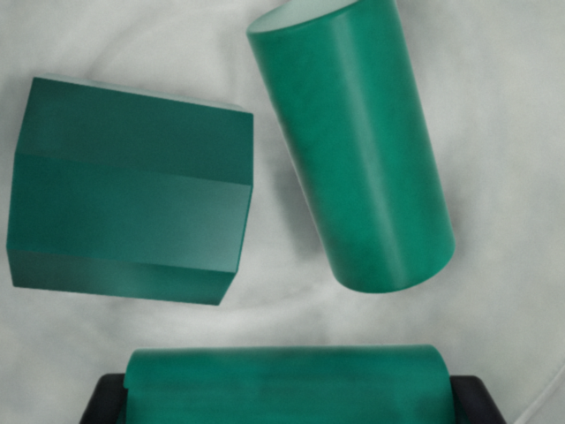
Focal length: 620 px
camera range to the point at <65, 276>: 0.112 m
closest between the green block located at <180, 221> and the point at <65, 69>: the green block located at <180, 221>
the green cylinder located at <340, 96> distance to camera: 0.114 m
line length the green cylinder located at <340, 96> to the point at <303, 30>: 0.014 m
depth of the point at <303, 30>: 0.108 m
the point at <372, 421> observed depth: 0.110 m
